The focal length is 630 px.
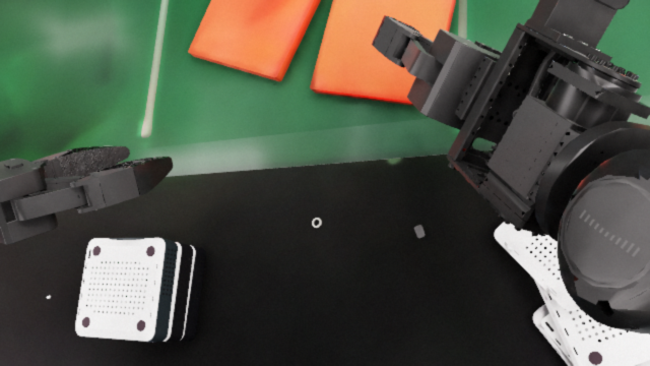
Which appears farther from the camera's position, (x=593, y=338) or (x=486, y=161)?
(x=593, y=338)

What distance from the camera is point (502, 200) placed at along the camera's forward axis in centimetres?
35.1

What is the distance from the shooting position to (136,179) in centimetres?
53.7

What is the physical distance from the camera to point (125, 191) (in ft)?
1.748

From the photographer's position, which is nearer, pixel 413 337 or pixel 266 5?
pixel 413 337

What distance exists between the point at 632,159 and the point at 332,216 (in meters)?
0.406

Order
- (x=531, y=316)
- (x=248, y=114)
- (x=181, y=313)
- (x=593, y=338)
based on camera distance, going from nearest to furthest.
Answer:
1. (x=593, y=338)
2. (x=531, y=316)
3. (x=181, y=313)
4. (x=248, y=114)

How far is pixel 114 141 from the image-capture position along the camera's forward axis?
797 mm

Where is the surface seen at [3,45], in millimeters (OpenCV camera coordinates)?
(-479, -205, 936)

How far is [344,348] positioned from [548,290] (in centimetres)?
20.1

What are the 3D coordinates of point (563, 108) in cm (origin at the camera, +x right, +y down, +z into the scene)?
(12.4, -3.9, 32.8)

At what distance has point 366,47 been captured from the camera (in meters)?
0.665

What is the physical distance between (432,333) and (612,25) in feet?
1.078

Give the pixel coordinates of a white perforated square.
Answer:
(95, 323)

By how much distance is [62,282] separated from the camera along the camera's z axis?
77.2cm

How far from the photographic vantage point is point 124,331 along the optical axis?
61.9 cm

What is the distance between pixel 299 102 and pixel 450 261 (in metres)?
0.247

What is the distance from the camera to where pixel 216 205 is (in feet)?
2.318
